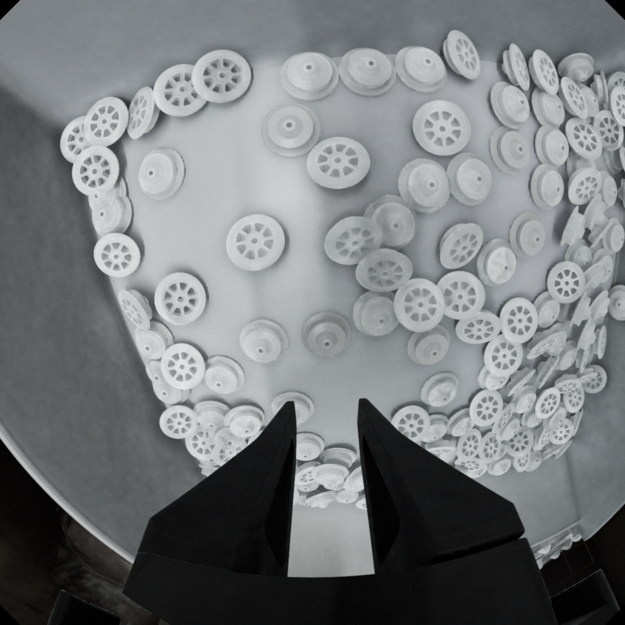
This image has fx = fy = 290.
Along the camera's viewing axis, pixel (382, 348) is 170 mm out.
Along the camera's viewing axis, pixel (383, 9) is 79 mm out.
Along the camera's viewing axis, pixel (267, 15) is 80 mm out.
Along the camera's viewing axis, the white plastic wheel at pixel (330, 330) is 156 mm out.
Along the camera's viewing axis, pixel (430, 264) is 149 mm out.
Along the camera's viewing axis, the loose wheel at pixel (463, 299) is 143 mm out.
